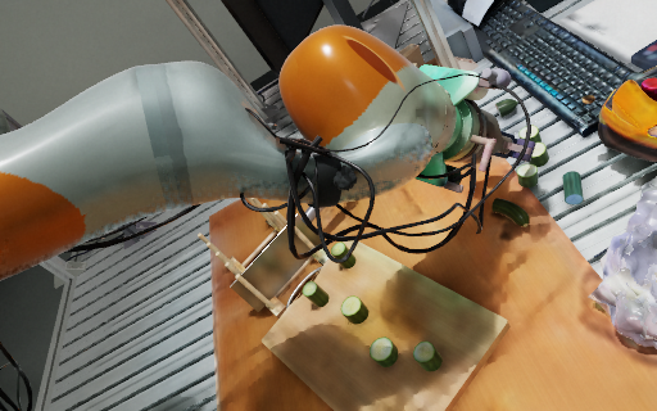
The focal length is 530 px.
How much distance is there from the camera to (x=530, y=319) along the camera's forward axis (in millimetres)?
694

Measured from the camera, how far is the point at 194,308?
104.7 cm

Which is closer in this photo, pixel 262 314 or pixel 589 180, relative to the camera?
pixel 589 180

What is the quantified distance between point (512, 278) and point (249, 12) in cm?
71.2

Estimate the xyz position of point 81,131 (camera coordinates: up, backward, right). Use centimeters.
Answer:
(5.8, -41.9, -19.5)

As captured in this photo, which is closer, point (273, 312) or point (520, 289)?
point (520, 289)

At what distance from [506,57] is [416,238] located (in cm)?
42.7

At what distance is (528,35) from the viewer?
104.4 centimetres

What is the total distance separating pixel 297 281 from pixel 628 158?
1.848ft

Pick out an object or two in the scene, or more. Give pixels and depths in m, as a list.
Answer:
- green cucumber (515,215): 0.782 m
- wooden dish rack (279,308): 0.910 m

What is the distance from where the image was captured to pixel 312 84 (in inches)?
19.45

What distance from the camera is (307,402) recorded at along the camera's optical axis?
2.561 feet

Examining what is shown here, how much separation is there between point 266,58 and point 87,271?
0.717m

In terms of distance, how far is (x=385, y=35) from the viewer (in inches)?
52.90

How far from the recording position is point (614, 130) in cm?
71.4

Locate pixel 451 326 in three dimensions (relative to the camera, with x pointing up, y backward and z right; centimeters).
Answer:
(-16.6, -72.5, 16.8)

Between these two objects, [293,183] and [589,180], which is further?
[589,180]

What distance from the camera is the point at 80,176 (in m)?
0.416
